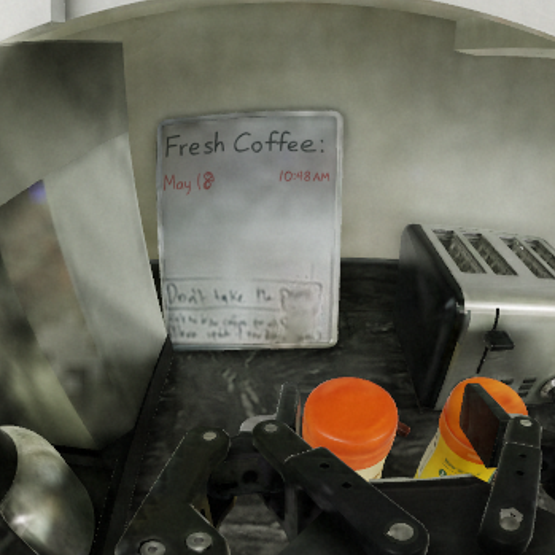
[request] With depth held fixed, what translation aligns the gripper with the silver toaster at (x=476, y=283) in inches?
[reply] 6.1 in to the right / 0.7 in up.
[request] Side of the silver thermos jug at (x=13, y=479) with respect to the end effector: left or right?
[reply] Left.
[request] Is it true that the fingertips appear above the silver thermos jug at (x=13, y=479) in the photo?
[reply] Yes.
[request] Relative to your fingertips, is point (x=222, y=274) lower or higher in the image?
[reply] Higher.
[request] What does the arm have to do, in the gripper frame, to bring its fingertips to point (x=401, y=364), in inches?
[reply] 3.9 in to the right / 5.1 in down / 15.2 in forward.
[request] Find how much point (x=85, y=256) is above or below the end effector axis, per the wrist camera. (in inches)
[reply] 2.4 in up.
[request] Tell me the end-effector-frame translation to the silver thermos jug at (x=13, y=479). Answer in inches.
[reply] 11.5 in to the left / 4.4 in down / 1.5 in forward.
